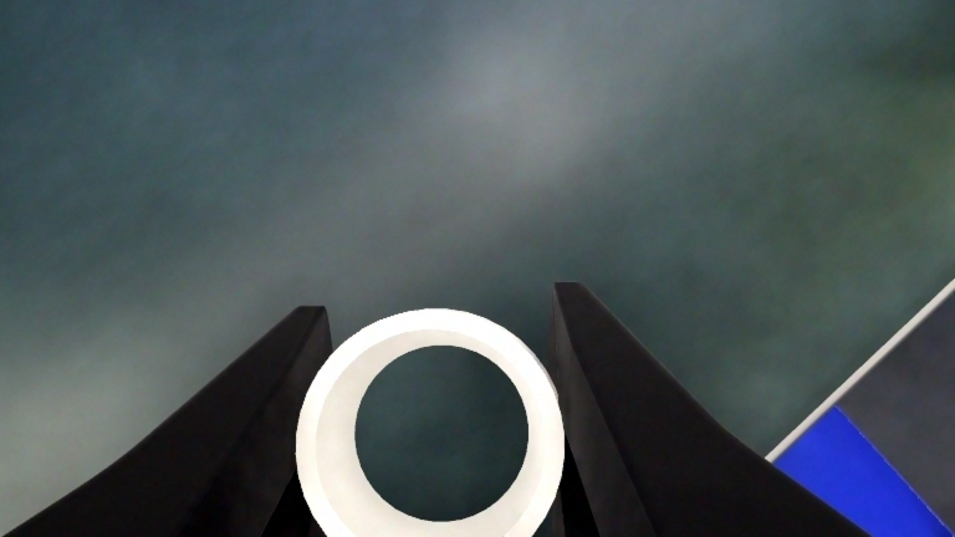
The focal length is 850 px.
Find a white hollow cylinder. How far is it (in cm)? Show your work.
Pixel: (337, 387)
Edge pixels: (298, 422), (561, 422)
Span in pixels = 561 - 298 = 263 px
True span: about 2.2 cm
Depth = focal length * true span / span in pixels = 850 * 2.2 / 263 = 7.1 cm
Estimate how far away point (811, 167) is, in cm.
13.6
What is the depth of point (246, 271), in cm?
13.1
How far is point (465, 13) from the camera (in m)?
0.137
